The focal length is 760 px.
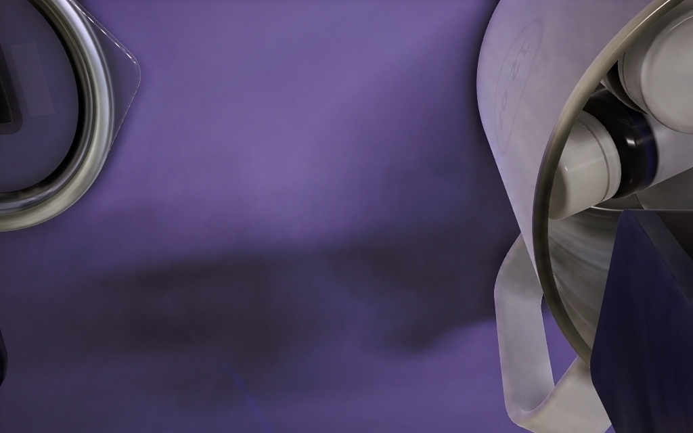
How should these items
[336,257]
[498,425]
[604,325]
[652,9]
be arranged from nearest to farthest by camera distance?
[604,325] < [652,9] < [336,257] < [498,425]

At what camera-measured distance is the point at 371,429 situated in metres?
0.259

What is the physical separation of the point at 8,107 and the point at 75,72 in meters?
0.025

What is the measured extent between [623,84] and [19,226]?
0.173m

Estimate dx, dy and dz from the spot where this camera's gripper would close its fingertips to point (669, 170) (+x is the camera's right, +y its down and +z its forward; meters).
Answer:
(0.075, -0.015, 0.080)

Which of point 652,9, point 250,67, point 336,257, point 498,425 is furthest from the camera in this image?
point 498,425

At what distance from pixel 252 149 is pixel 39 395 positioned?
0.394 feet

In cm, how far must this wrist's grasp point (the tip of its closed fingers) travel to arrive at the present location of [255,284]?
15.9

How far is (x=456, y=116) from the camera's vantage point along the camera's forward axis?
0.215m

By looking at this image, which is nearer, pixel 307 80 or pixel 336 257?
pixel 307 80

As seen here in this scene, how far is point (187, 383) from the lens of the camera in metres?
0.257

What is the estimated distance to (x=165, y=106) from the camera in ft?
0.719

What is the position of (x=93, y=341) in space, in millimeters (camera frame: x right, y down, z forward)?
(-84, 42, 252)

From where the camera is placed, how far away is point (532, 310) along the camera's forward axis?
0.205m

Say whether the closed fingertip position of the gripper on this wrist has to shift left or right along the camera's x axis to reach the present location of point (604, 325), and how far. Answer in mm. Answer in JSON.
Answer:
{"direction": "right", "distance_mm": 32}

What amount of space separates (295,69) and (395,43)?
29 mm

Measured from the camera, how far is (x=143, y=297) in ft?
0.802

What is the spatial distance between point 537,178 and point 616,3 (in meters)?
0.030

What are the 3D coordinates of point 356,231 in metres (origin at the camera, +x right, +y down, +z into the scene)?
(0.003, 0.005, 0.231)

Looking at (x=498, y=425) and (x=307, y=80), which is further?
(x=498, y=425)

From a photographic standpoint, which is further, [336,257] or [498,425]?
[498,425]

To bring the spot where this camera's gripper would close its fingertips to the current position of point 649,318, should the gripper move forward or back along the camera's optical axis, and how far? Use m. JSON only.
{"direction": "back", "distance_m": 0.017}

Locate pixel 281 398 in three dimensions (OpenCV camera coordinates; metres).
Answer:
(-0.022, 0.061, 0.256)

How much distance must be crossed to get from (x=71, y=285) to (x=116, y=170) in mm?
44

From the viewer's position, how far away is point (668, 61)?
4.71 inches

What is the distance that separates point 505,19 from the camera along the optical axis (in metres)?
0.182

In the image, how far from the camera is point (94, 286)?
0.244 meters
